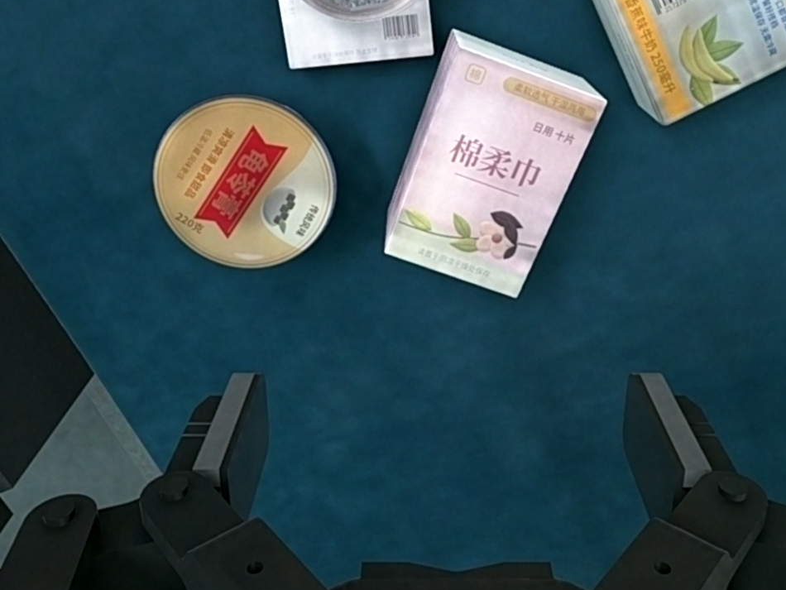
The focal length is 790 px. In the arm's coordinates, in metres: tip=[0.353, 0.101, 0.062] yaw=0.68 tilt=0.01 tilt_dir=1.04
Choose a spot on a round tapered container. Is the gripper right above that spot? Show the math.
Round tapered container: at (246, 156)
Spot straight below the gripper: (434, 193)
Offset right in the image ≈ -0.078 m
Offset up in the image ≈ 0.016 m
Image right, in the arm's axes = (cos(yaw), sin(yaw)) = (cos(0.68), sin(0.68)) = (0.778, 0.629)
Image up, in the arm's axes = (-sin(yaw), cos(yaw)) = (-0.629, 0.778)
Move = offset right × image right + offset up × image up = -0.078 × (0.778, 0.629) + 0.016 × (-0.629, 0.778) = (-0.071, -0.037) m
New position = tip + move = (0.353, 0.101) + (-0.071, -0.037) = (0.282, 0.064) m
Distance to move = √((-0.071)² + (-0.037)²) = 0.080 m
Lined up (within 0.02 m)? 0.080 ≥ 0.02, so no
